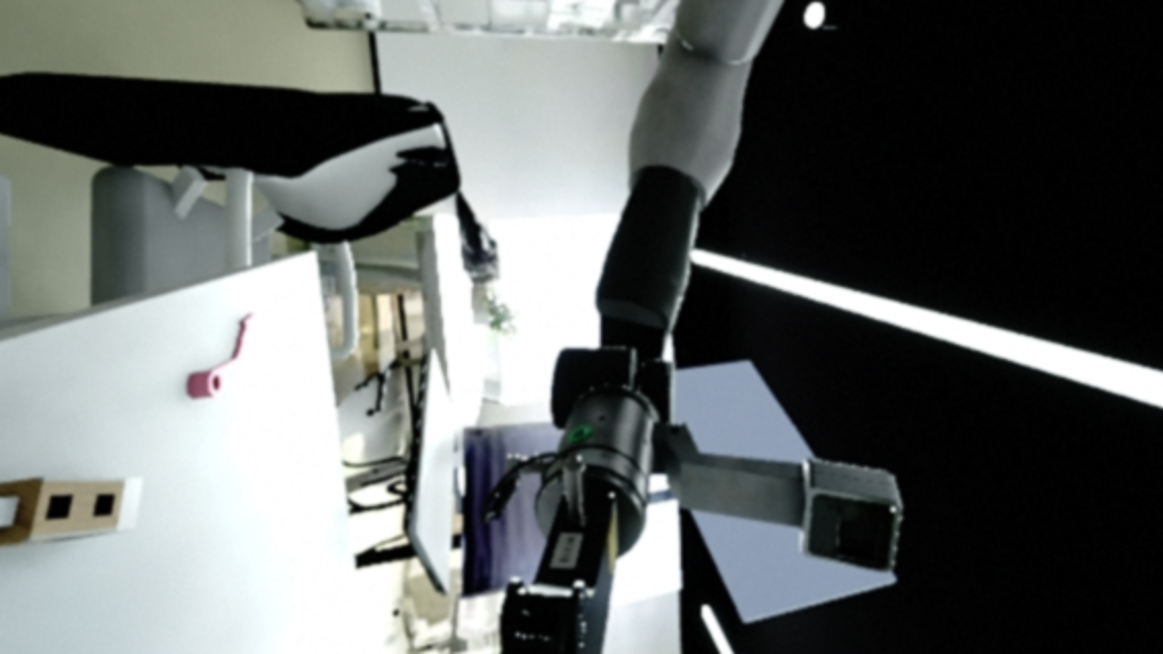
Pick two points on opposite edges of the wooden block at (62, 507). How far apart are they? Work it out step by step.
True span ≈ 3.3 cm
Opposite edges: (59, 475), (66, 540)
Span in pixels = √((66 - 59)² + (540 - 475)²) = 65 px
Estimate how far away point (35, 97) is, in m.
0.64
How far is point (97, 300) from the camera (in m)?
0.72
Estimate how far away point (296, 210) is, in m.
1.12
